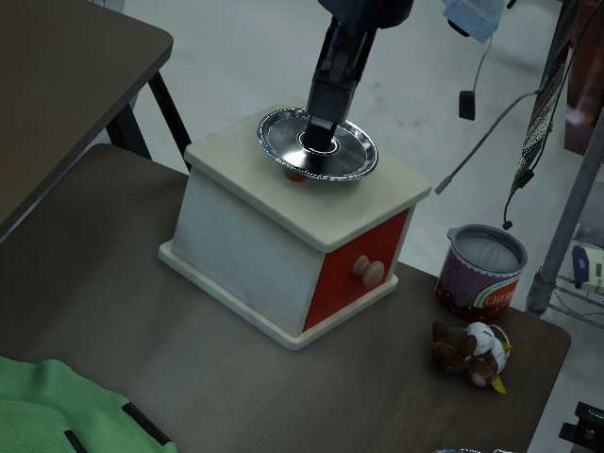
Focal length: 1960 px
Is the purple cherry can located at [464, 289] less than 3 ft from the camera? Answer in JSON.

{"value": false}

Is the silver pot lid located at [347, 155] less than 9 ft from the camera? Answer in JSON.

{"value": true}

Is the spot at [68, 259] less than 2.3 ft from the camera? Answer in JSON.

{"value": false}

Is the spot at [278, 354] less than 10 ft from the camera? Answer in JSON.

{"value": true}

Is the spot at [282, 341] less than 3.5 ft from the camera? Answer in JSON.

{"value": false}

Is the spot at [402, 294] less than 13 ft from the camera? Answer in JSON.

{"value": true}

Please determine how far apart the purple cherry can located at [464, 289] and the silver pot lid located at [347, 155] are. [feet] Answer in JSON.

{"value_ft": 0.5}

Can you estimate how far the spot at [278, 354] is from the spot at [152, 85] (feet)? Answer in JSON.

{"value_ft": 0.9}

